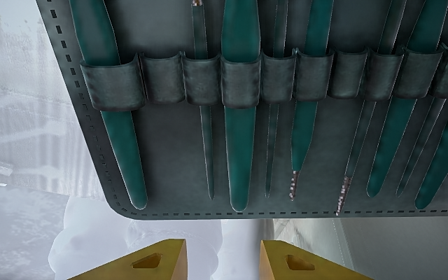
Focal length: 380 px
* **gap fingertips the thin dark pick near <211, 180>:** 3.1cm
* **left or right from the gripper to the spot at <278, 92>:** right
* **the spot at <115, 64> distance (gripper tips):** 5.2cm
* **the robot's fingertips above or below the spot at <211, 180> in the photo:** below
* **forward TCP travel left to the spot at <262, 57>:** 2.2cm
